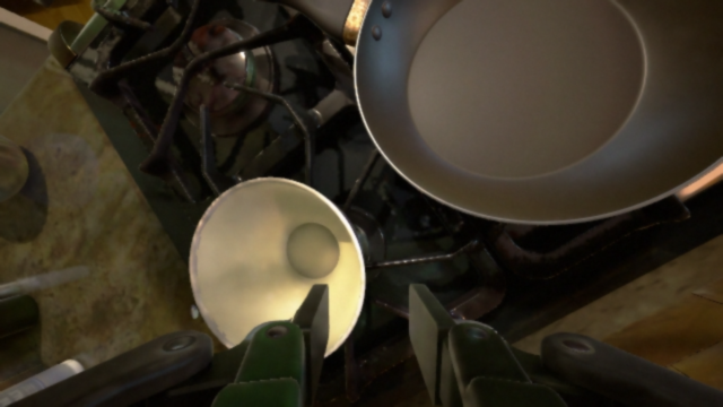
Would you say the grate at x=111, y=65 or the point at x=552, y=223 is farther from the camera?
the grate at x=111, y=65
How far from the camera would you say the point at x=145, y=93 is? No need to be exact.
31 centimeters
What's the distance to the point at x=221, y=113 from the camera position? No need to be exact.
27 centimeters
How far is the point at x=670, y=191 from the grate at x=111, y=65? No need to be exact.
48 centimeters
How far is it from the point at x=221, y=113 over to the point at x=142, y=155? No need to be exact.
14 centimeters
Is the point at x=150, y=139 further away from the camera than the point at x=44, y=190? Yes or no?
no
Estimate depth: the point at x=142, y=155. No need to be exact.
31 centimeters
